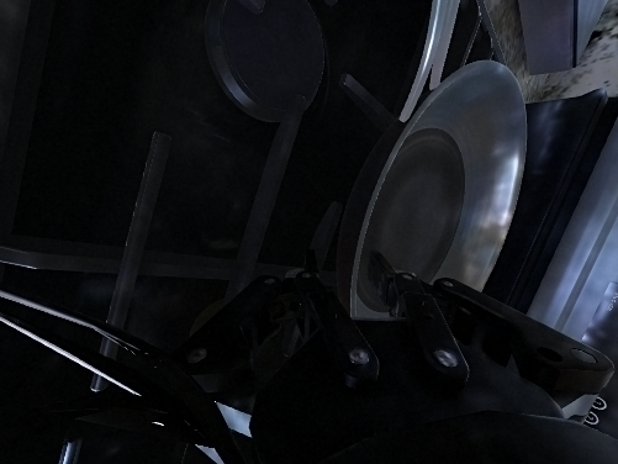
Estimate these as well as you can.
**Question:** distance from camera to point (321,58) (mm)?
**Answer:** 162 mm.

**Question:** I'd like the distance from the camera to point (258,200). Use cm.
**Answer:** 14.4 cm.

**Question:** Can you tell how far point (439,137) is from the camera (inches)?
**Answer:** 8.5 in.

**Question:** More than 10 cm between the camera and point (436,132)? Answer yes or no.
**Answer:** Yes.

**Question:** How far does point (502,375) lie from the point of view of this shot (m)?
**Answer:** 0.069 m.

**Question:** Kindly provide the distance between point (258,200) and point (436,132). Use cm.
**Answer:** 17.7 cm.

